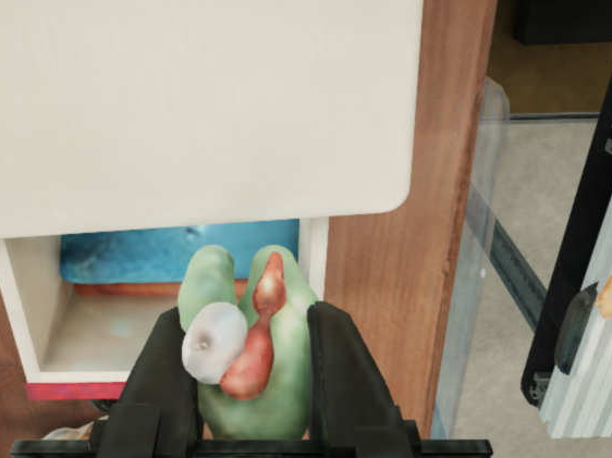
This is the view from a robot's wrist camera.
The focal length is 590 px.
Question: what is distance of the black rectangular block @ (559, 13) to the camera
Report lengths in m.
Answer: roughly 0.706 meters

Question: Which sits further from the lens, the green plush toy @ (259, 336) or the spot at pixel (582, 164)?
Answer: the spot at pixel (582, 164)

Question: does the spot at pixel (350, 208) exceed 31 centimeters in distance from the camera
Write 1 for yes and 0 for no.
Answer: 0

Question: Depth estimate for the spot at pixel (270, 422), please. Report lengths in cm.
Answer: roughly 13.3 centimeters

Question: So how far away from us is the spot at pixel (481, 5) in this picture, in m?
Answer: roughly 0.241 meters

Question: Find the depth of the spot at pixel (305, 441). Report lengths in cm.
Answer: roughly 12.4 centimeters

